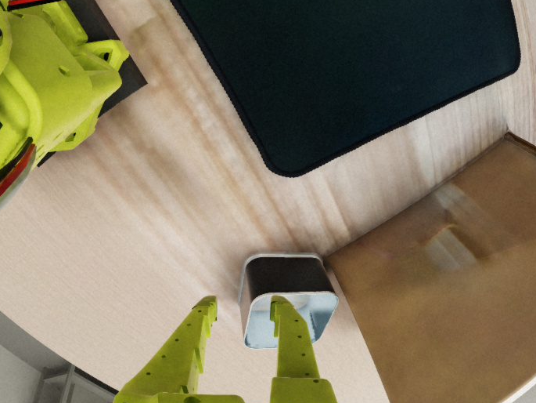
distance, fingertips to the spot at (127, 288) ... 4.9 inches.
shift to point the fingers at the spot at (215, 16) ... Left by 0.6 inches, then up by 5.3 inches.
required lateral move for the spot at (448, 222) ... Right.
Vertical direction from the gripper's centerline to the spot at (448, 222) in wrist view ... Up.
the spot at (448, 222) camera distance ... 6.6 inches.
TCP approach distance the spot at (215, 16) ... 1.7 inches.
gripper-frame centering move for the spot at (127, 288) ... Left by 3.6 inches, then down by 1.9 inches.
